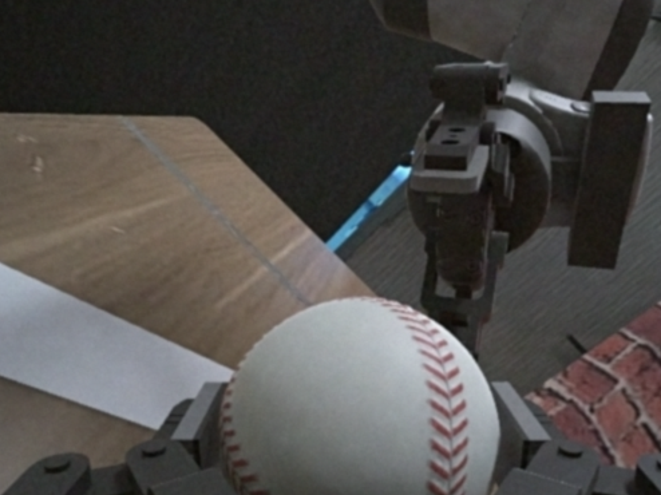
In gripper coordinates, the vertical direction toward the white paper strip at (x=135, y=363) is down.
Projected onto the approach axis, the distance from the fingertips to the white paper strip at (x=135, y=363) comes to 16 centimetres.
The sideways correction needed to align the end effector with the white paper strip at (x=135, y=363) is 13 centimetres to the left.
